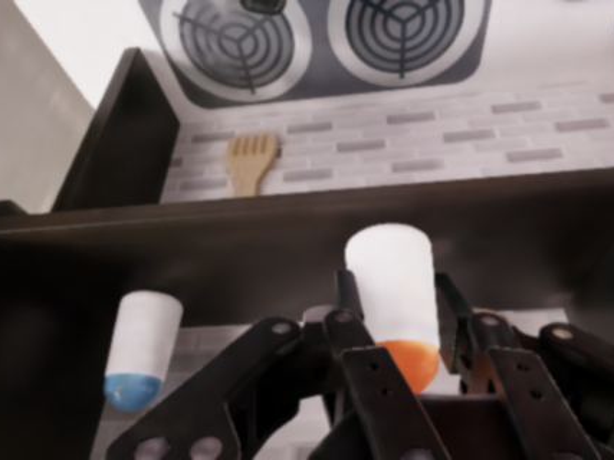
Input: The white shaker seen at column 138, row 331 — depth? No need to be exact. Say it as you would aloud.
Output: twenty-three centimetres
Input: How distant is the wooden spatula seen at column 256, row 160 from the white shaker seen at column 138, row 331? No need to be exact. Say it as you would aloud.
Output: eighteen centimetres
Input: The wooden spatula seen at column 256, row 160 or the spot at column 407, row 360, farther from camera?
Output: the wooden spatula seen at column 256, row 160
